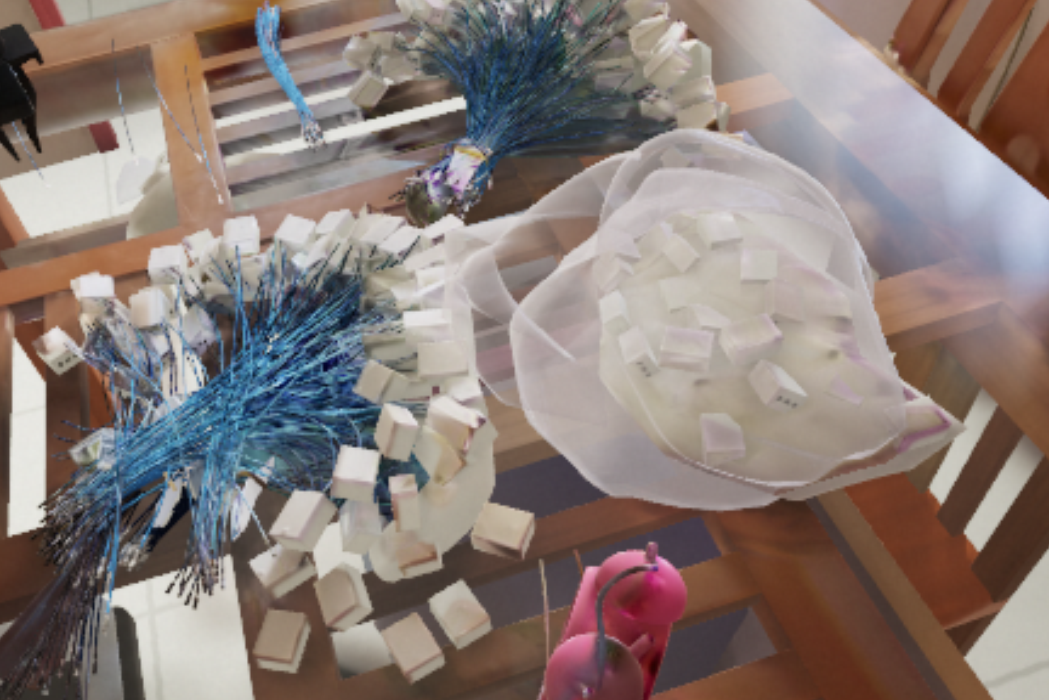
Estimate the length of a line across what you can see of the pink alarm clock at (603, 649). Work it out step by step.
Actual size ≈ 4.9 cm
Edge pixels: (561, 633), (657, 670)
Size in the image = sqrt((657 - 561)^2 + (670 - 633)^2) = 103 px
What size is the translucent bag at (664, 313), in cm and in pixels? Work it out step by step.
Actual size ≈ 23.7 cm
Edge pixels: (595, 163), (754, 507)
Size in the image = sqrt((754 - 595)^2 + (507 - 163)^2) = 379 px
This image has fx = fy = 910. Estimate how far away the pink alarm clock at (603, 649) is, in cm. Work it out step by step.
Distance = focal length * actual size / size in the image = 910 * 4.9 / 103 = 43.3 cm
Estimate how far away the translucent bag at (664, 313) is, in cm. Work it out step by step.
Distance = focal length * actual size / size in the image = 910 * 23.7 / 379 = 56.9 cm
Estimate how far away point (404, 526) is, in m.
0.550
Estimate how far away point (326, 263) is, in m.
0.694
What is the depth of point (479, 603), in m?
0.554
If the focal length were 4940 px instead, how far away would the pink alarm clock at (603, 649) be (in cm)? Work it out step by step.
Distance = focal length * actual size / size in the image = 4940 * 4.9 / 103 = 235.0 cm
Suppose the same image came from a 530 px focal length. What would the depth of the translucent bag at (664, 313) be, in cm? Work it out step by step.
Distance = focal length * actual size / size in the image = 530 * 23.7 / 379 = 33.1 cm
